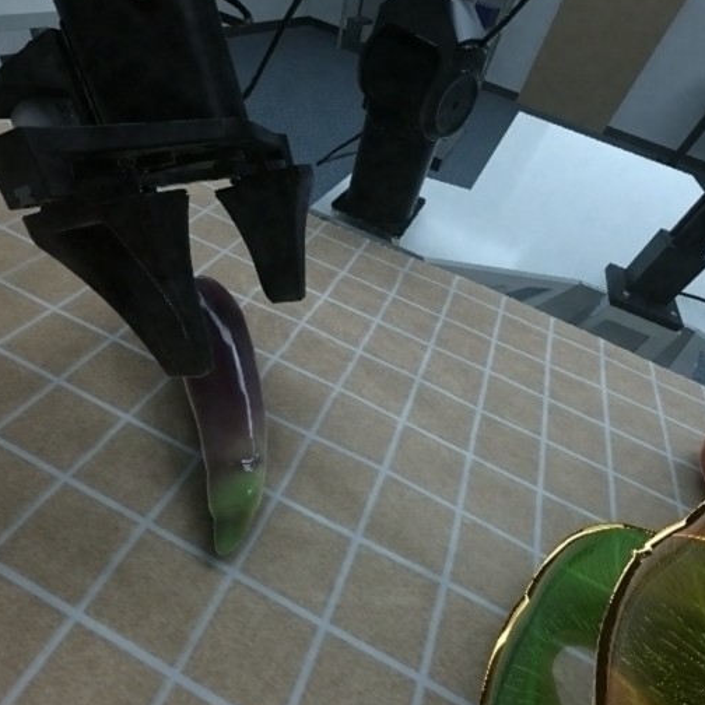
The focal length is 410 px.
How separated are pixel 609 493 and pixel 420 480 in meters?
0.13

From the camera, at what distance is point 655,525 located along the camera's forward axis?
0.857ft

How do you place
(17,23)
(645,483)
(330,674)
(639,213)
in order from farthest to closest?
1. (17,23)
2. (639,213)
3. (645,483)
4. (330,674)

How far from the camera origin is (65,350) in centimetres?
25.3

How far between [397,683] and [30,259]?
0.34 metres

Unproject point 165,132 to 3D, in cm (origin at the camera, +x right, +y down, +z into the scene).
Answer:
(-6.4, -7.6, 13.4)

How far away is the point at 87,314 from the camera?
27.3 centimetres

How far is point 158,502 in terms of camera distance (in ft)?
0.69

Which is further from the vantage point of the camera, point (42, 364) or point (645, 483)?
point (645, 483)

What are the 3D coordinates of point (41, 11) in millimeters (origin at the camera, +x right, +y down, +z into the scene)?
(-567, -622, 698)

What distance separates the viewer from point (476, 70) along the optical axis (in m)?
0.29

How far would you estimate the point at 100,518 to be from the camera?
20.1 centimetres

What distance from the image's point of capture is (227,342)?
230 mm

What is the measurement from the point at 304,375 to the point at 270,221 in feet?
0.34

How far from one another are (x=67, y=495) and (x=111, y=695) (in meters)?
0.08

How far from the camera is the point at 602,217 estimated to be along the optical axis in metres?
0.56

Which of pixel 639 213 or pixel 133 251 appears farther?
pixel 639 213

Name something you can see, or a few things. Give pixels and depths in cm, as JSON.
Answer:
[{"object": "purple eggplant", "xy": [232, 393], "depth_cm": 21.7}]
